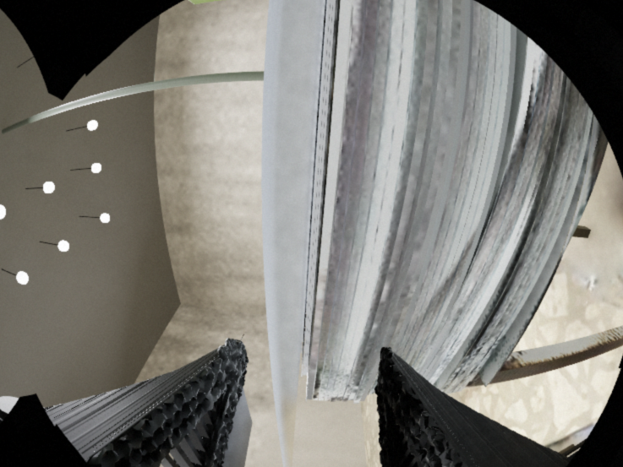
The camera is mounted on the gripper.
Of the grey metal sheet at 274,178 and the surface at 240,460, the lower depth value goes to the grey metal sheet at 274,178.
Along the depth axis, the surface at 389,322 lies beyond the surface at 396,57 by 2.5 inches.
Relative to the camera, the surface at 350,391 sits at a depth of 7.6 inches.
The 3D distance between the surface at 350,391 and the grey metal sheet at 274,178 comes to 8.6 inches.
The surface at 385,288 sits 5.6 inches from the camera.
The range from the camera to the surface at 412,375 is 2.6 inches.
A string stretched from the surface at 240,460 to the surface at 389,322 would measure 5.4 inches.
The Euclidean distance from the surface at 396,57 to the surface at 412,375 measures 4.4 inches.
